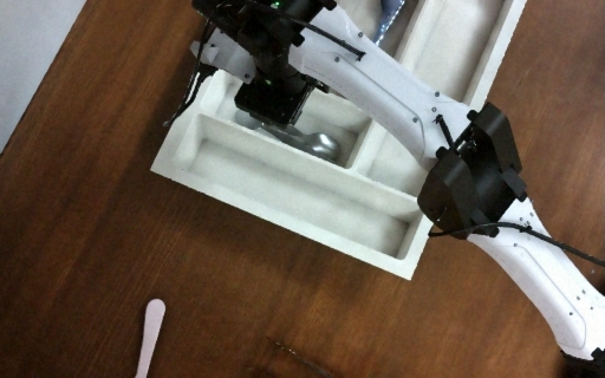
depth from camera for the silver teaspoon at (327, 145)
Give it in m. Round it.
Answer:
1.6 metres
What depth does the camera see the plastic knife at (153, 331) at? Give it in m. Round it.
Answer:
1.5 metres
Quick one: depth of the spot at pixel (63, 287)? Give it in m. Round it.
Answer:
1.5 metres
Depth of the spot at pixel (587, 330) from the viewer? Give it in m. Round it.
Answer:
1.3 metres
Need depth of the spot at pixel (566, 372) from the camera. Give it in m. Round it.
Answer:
1.5 metres
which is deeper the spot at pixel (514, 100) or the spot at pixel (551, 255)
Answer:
The spot at pixel (514, 100)
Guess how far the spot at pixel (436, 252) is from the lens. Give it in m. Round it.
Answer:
1.5 metres
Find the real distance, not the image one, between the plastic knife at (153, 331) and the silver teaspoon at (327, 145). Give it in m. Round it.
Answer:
0.3 metres
